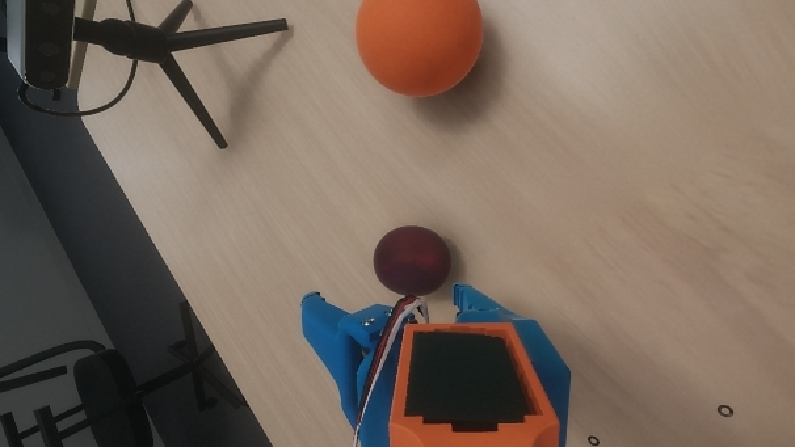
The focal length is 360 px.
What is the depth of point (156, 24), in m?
0.408
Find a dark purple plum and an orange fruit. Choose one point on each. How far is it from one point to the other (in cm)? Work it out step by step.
Dark purple plum: at (415, 268), depth ≈ 23.2 cm
Orange fruit: at (407, 4), depth ≈ 18.1 cm
Offset in the image plane ≈ 13.8 cm
Depth offset = 23.2 − 18.1 = 5.1 cm
Total distance = √(offset in the image plane² + depth offset²) = √(13.8² + 5.1²) = 14.7 cm
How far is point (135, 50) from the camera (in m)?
0.277
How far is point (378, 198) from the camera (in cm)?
29.6
